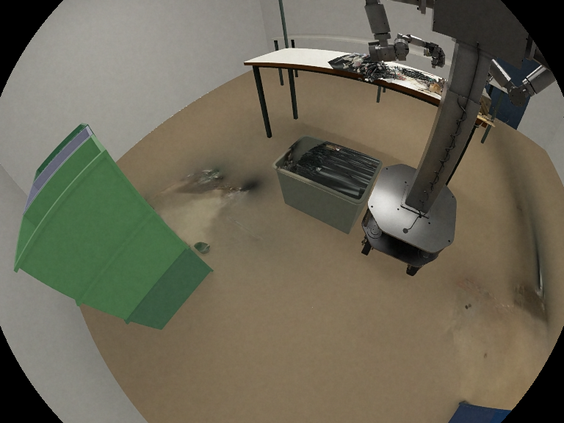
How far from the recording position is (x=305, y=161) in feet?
4.230

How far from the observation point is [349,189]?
1.174 meters

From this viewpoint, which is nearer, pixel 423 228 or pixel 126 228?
pixel 126 228

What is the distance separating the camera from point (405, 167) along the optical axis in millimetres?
1126

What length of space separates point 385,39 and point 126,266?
144.7 cm

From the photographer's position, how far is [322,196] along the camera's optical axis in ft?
4.002

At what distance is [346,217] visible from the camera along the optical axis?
1.232 m

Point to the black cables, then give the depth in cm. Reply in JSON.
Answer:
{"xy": [424, 77], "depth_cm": 93.2}

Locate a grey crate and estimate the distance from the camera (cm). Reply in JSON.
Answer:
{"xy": [329, 211], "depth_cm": 129.6}

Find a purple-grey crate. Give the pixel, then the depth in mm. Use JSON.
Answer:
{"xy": [90, 134], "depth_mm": 721}

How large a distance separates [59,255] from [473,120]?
1576mm

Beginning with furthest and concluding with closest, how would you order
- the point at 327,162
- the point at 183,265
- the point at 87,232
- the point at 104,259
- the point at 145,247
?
1. the point at 327,162
2. the point at 183,265
3. the point at 145,247
4. the point at 104,259
5. the point at 87,232

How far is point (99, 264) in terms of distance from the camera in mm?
628

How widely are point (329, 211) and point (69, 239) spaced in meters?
1.362

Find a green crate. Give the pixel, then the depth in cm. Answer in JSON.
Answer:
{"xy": [137, 269], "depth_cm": 81.8}

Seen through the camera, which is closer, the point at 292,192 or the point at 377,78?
the point at 377,78

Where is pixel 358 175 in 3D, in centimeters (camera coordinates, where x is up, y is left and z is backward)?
(21.3, -45.1, -116.3)

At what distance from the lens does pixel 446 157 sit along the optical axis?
0.638 meters

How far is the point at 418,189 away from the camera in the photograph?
0.842m

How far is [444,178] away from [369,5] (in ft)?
2.487

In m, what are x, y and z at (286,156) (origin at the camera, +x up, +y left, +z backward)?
(0.366, -0.032, -1.372)
